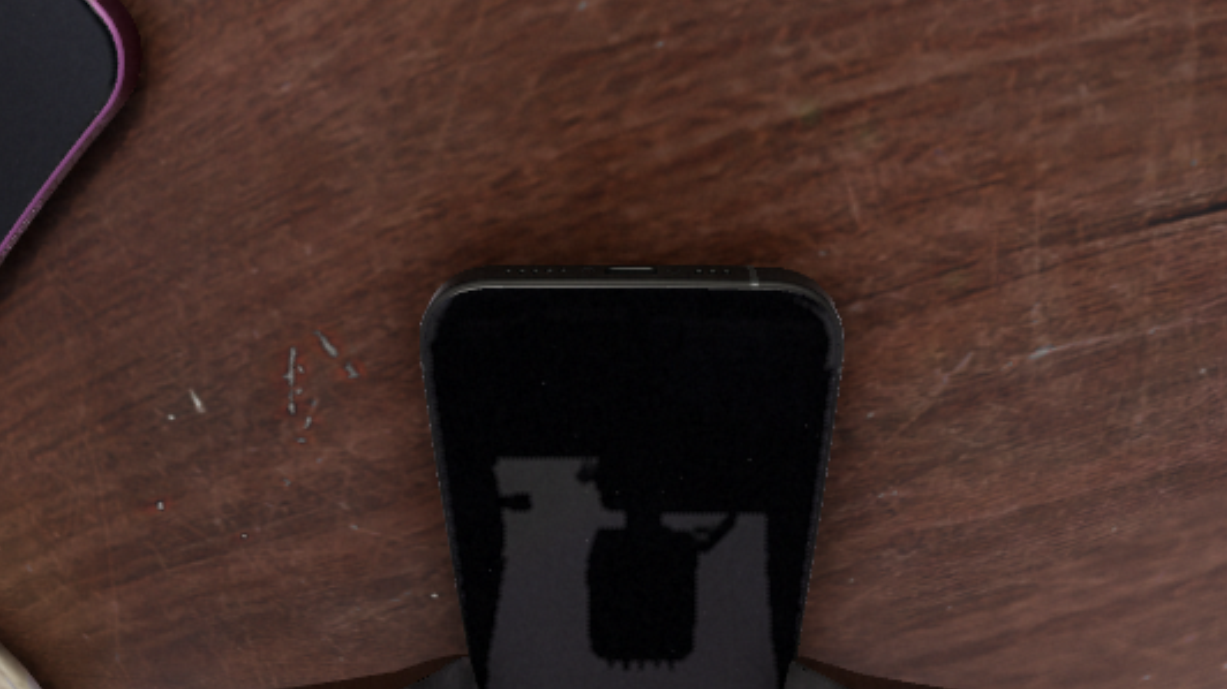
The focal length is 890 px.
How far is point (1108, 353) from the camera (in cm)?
15.4
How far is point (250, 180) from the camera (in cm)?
14.0
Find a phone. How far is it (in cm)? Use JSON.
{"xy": [607, 459], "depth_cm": 15.6}
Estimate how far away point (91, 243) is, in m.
0.146
